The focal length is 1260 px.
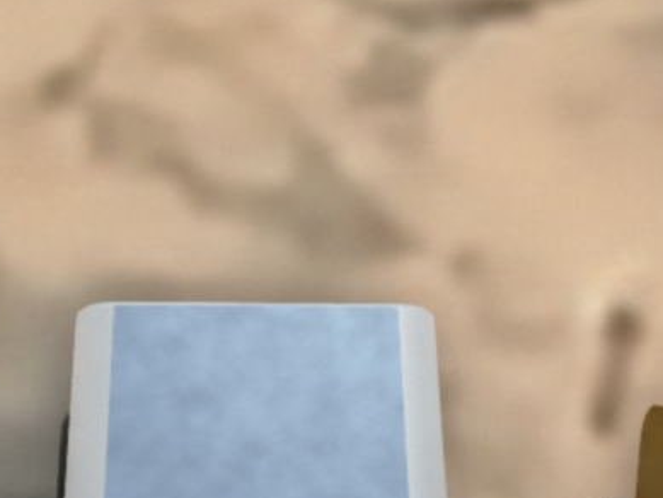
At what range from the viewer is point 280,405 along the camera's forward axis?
97 millimetres

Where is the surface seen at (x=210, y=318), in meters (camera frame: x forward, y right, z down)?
(0.100, -0.010, 0.005)

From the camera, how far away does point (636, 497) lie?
10.7 centimetres

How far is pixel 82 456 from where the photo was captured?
0.312 feet

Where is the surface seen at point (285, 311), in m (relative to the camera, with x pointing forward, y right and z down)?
(0.101, -0.004, 0.005)

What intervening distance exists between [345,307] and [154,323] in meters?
0.015

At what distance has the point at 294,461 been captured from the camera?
95 mm

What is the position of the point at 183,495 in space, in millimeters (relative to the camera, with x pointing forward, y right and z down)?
(94, -11, 18)

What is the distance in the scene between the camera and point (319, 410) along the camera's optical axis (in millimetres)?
97

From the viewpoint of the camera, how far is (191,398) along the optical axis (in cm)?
9.7

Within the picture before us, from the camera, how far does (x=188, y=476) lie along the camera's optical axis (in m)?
0.094

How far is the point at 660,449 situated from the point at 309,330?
0.095ft

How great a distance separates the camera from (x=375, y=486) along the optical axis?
0.095m

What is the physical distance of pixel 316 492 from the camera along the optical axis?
3.72 inches

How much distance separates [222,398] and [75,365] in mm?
12
